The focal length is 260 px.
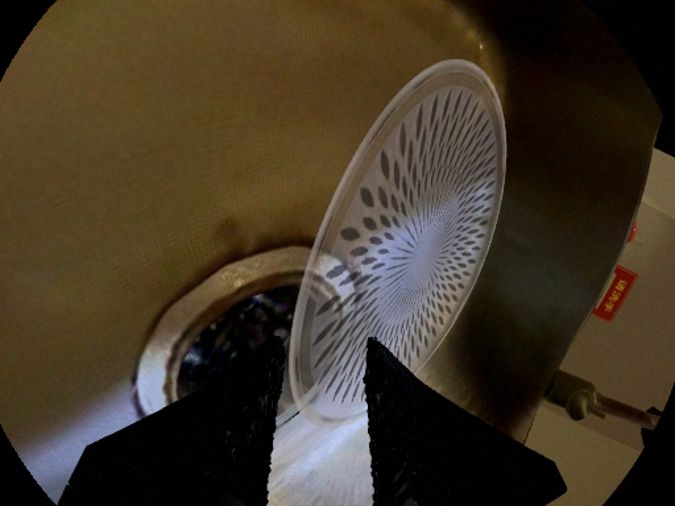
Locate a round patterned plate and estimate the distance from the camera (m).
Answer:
[435, 225], 0.160 m

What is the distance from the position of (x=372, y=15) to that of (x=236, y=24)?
5.3cm

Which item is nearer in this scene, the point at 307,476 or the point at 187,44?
the point at 187,44

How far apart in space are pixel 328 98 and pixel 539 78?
209 mm

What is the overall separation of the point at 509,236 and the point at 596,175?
118mm

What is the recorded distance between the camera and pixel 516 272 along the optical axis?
0.246 meters

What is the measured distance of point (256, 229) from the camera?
2.97 inches

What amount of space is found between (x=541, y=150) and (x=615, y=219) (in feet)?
0.334

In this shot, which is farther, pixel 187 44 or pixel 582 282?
pixel 582 282

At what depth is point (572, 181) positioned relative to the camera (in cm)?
16.6

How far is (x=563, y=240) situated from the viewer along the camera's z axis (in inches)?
7.62

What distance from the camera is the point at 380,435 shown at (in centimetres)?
6.6

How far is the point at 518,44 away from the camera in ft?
0.381

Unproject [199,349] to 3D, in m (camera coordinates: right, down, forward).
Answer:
(-0.064, 0.045, 0.104)

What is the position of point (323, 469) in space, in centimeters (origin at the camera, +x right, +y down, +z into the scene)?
(-1.2, 18.7, 17.0)

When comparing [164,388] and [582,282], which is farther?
[582,282]

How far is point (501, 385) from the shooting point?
0.240 metres

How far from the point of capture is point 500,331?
268mm
